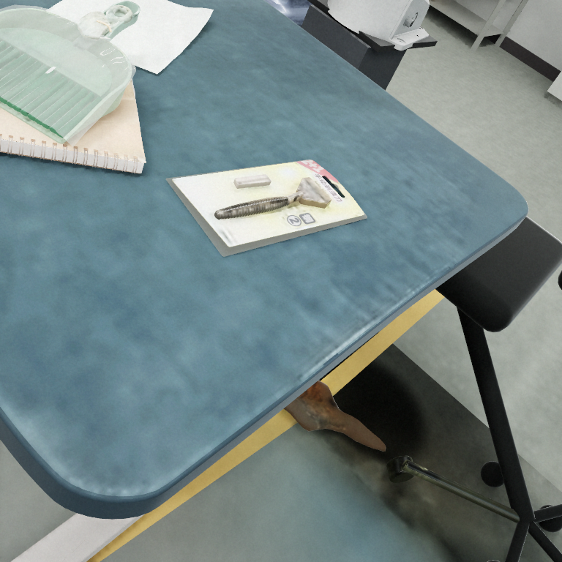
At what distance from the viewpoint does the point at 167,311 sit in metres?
0.45

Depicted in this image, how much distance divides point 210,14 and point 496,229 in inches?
18.53

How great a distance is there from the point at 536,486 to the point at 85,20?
1442 mm

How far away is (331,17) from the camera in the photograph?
41.32 inches

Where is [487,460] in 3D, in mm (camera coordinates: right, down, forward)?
(511, 444, 1501)

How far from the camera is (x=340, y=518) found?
124.2 cm

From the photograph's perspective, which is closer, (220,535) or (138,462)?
(138,462)

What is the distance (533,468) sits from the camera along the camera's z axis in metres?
1.54

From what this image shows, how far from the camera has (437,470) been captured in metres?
1.42

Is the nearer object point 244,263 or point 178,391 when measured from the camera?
point 178,391

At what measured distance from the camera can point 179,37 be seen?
0.76m

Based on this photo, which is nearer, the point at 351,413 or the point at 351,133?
the point at 351,133

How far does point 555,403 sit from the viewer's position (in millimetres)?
1752

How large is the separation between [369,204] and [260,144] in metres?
0.14

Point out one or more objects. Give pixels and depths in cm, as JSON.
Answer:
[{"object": "packaged razor", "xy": [244, 221], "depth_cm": 54.5}, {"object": "green dustpan", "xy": [84, 63], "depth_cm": 56.3}]

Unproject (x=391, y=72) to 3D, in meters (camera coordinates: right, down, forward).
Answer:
(0.206, -0.390, 1.134)

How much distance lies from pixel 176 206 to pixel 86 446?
244 millimetres

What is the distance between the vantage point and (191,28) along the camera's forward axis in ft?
2.59
